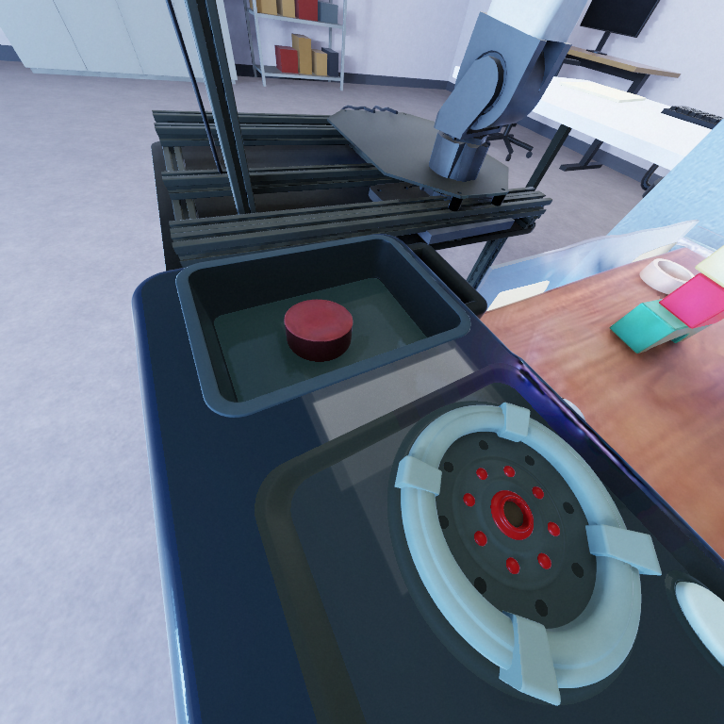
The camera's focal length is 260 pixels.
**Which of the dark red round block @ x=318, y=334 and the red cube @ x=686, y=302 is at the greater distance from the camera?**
the red cube

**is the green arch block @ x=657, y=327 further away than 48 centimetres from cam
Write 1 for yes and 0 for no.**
0

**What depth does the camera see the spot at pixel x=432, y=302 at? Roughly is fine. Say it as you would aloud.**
seventeen centimetres

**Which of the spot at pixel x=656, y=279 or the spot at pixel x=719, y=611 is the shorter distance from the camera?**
the spot at pixel x=719, y=611

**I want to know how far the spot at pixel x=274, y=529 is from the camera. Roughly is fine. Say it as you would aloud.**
nine centimetres

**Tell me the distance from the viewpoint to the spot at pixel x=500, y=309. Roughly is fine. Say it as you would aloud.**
twenty-three centimetres

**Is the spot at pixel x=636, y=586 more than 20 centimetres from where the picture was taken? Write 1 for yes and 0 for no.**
0

